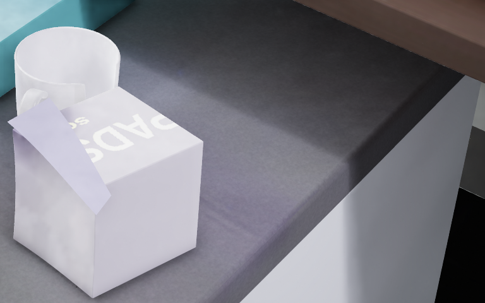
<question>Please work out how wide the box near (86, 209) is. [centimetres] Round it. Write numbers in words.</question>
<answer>Twelve centimetres.</answer>
